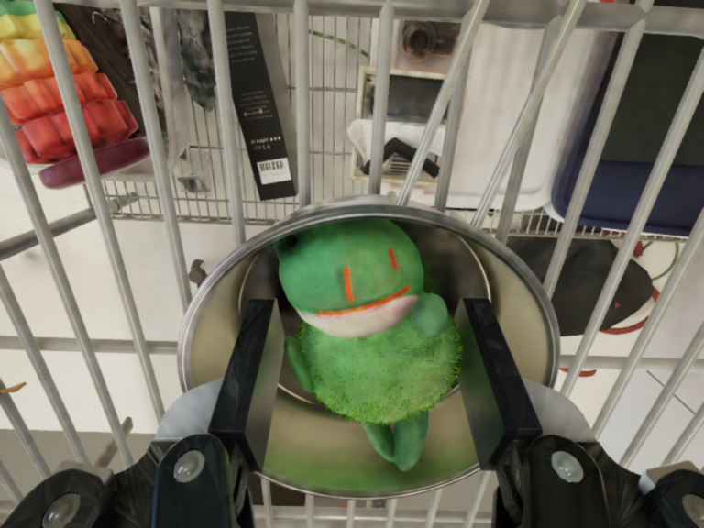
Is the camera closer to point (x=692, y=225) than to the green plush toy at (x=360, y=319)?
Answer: No.
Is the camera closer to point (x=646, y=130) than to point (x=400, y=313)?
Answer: No.
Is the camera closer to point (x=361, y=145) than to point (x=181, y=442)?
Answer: No.
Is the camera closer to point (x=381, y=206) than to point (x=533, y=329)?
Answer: Yes.
